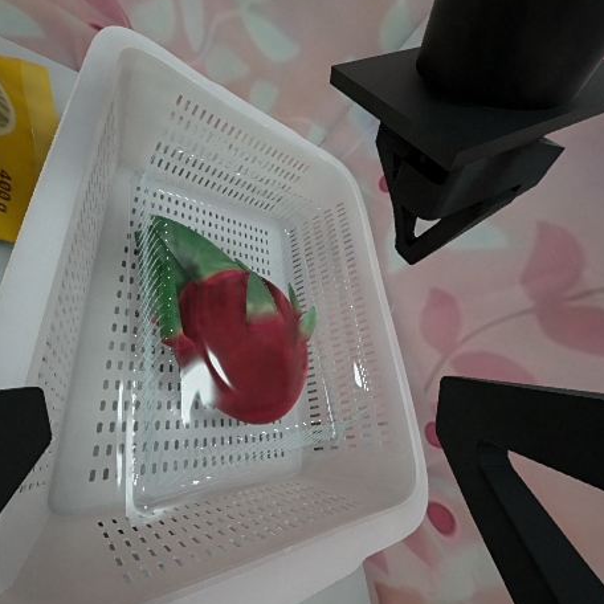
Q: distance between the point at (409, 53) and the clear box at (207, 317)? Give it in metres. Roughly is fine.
roughly 0.15 m

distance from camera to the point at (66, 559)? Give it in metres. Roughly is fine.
The point at (66, 559) sits about 0.13 m away.

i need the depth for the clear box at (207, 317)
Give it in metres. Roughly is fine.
Depth: 0.15 m.

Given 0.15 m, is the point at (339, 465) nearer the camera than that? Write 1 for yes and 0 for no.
0

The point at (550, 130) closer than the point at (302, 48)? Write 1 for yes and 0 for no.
1

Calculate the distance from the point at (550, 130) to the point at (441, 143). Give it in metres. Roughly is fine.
approx 0.05 m

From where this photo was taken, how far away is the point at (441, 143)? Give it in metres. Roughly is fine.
Its depth is about 0.09 m.

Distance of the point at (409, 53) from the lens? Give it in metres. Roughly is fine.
Close to 0.12 m.

